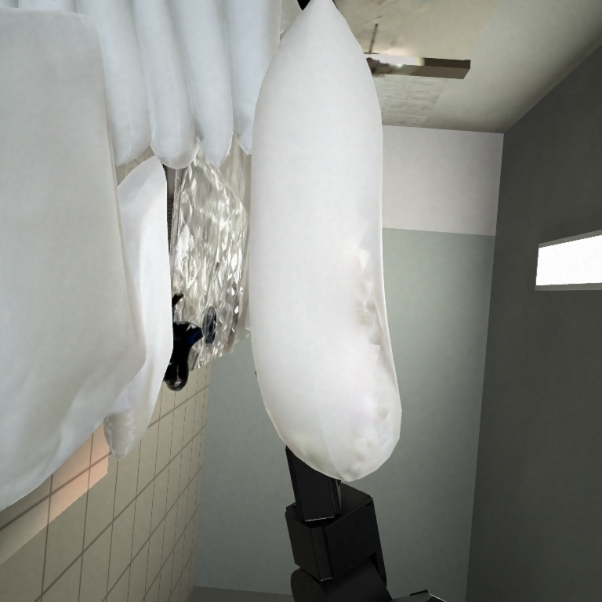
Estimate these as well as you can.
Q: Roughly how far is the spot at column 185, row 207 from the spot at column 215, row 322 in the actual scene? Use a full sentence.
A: The distance of the spot at column 185, row 207 from the spot at column 215, row 322 is about 383 mm.
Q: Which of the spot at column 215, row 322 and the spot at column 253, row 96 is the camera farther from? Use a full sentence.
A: Of the spot at column 215, row 322 and the spot at column 253, row 96, the one with the larger depth is the spot at column 215, row 322.
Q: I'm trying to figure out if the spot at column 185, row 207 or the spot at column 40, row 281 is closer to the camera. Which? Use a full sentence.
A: Between the spot at column 40, row 281 and the spot at column 185, row 207, the nearer to the camera turns out to be the spot at column 40, row 281.
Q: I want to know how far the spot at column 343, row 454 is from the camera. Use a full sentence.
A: The camera is separated from the spot at column 343, row 454 by 230 mm.
